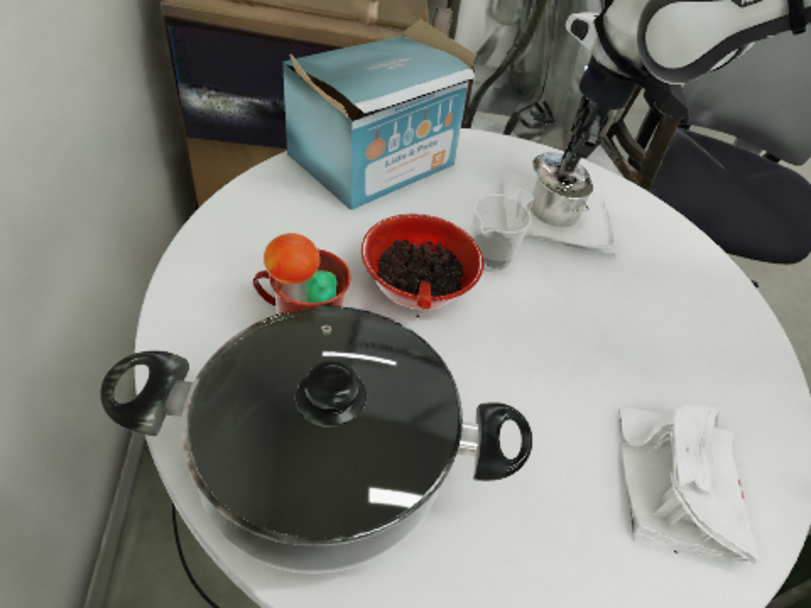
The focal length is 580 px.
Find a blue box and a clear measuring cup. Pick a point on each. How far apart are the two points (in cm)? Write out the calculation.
Blue box: at (355, 151), depth ≈ 80.1 cm
Clear measuring cup: at (502, 211), depth ≈ 86.3 cm
Gap across the image ≈ 21.8 cm
Depth gap = 86.3 − 80.1 = 6.2 cm
Total distance = √(gap across the image² + depth gap²) = √(21.8² + 6.2²) = 22.7 cm
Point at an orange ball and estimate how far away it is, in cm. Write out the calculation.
Pixel: (283, 259)
Edges: (263, 258), (319, 258)
Span in the image = 319 − 263 = 56 px
True span ≈ 5.9 cm
Distance = focal length × true span / span in the image = 580 × 5.9 / 56 = 61.1 cm
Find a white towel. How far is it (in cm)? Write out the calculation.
Pixel: (676, 461)
Edges: (677, 407), (698, 555)
Span in the image = √((698 − 677)² + (555 − 407)²) = 149 px
True span ≈ 16.1 cm
Distance = focal length × true span / span in the image = 580 × 16.1 / 149 = 62.7 cm
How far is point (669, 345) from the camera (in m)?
0.839
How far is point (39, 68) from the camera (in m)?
0.841
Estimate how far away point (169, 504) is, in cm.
124.6
